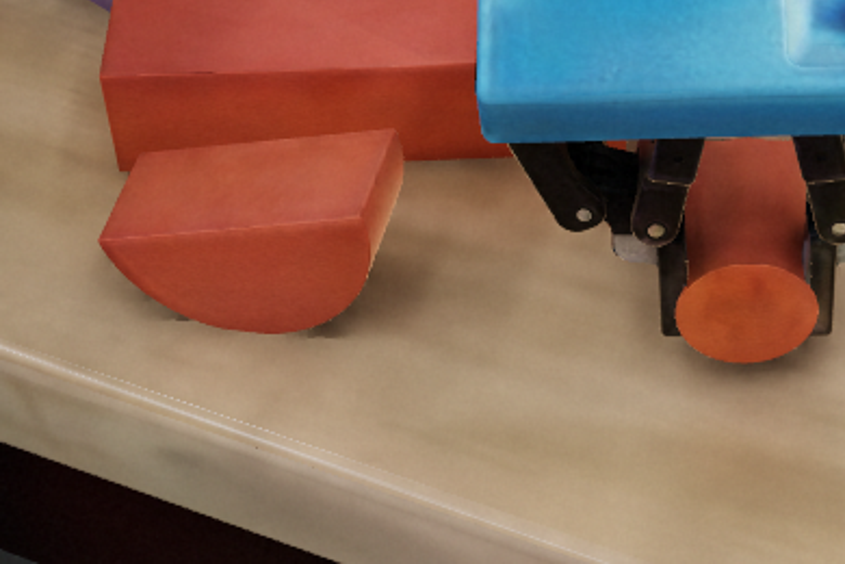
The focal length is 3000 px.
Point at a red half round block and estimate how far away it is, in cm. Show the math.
Location: (274, 228)
Edge pixels: (104, 253), (385, 226)
Size in pixels = √((385 − 104)² + (253 − 226)²) = 282 px
Real size ≈ 8.0 cm
Depth = focal length × real size ÷ size in pixels = 3000 × 8.0 ÷ 282 = 85.1 cm
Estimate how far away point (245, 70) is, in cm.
85.2
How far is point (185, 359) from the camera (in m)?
0.819
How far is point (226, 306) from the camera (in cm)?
82.1
